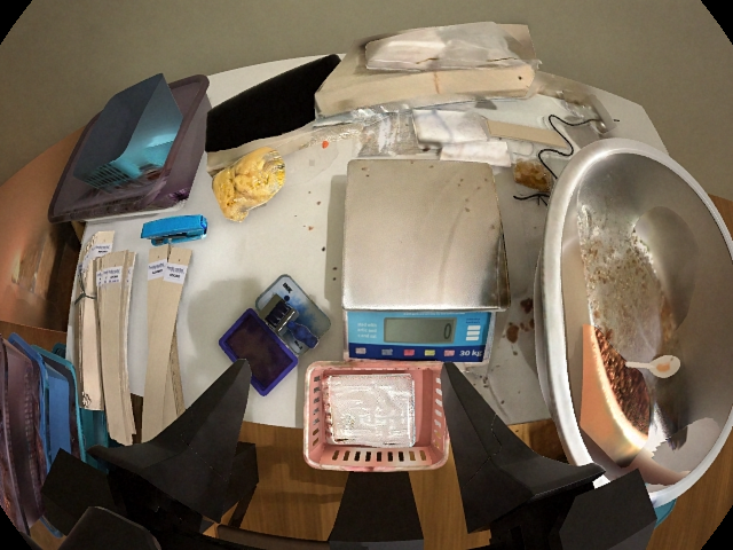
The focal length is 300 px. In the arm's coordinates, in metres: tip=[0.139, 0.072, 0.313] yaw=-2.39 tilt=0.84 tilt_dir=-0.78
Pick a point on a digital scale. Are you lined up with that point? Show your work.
Digital scale: at (392, 298)
Spot straight below the gripper: (367, 359)
Gap right in the image ≈ 0.030 m
Gap up in the image ≈ 0.067 m
Image right, in the arm's axes = (cos(yaw), sin(yaw)) = (cos(-2.39), sin(-2.39)) = (-0.731, -0.683)
Image up, in the arm's axes = (-sin(yaw), cos(yaw)) = (0.683, -0.731)
Move = gap right × image right + gap up × image up = 0.030 × (-0.731, -0.683) + 0.067 × (0.683, -0.731) = (0.024, -0.069) m
Target = tip + move = (0.139, 0.072) + (0.024, -0.069) = (0.163, 0.003) m
Distance to move = √(0.024² + (-0.069)²) = 0.073 m
Lined up (within 0.02 m)? 0.073 ≥ 0.02, so no
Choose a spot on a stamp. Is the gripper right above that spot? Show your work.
Stamp: at (269, 315)
Spot straight below the gripper: (367, 359)
Gap right in the image ≈ -0.131 m
Gap up in the image ≈ 0.055 m
Image right, in the arm's axes = (cos(yaw), sin(yaw)) = (cos(-2.39), sin(-2.39)) = (-0.731, -0.683)
Image up, in the arm's axes = (-sin(yaw), cos(yaw)) = (0.683, -0.731)
Move = gap right × image right + gap up × image up = -0.131 × (-0.731, -0.683) + 0.055 × (0.683, -0.731) = (0.133, 0.049) m
Target = tip + move = (0.139, 0.072) + (0.133, 0.049) = (0.272, 0.121) m
Distance to move = √(0.133² + 0.049²) = 0.142 m
Lined up (within 0.02 m)? 0.142 ≥ 0.02, so no
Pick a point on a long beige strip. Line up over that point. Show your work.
Long beige strip: at (150, 387)
Spot straight below the gripper: (367, 359)
Gap right in the image ≈ -0.338 m
Gap up in the image ≈ -0.069 m
Image right, in the arm's axes = (cos(yaw), sin(yaw)) = (cos(-2.39), sin(-2.39)) = (-0.731, -0.683)
Image up, in the arm's axes = (-sin(yaw), cos(yaw)) = (0.683, -0.731)
Move = gap right × image right + gap up × image up = -0.338 × (-0.731, -0.683) + (-0.069) × (0.683, -0.731) = (0.200, 0.281) m
Target = tip + move = (0.139, 0.072) + (0.200, 0.281) = (0.339, 0.353) m
Distance to move = √(0.200² + 0.281²) = 0.345 m
Lined up to begin with (within 0.02 m)? 0.345 ≥ 0.02, so no
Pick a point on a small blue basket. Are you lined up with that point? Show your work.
Small blue basket: at (113, 167)
Spot straight below the gripper: (367, 359)
Gap right in the image ≈ -0.350 m
Gap up in the image ≈ 0.231 m
Image right, in the arm's axes = (cos(yaw), sin(yaw)) = (cos(-2.39), sin(-2.39)) = (-0.731, -0.683)
Image up, in the arm's axes = (-sin(yaw), cos(yaw)) = (0.683, -0.731)
Move = gap right × image right + gap up × image up = -0.350 × (-0.731, -0.683) + 0.231 × (0.683, -0.731) = (0.414, 0.070) m
Target = tip + move = (0.139, 0.072) + (0.414, 0.070) = (0.553, 0.142) m
Distance to move = √(0.414² + 0.070²) = 0.420 m
Lined up (within 0.02 m)? 0.420 ≥ 0.02, so no
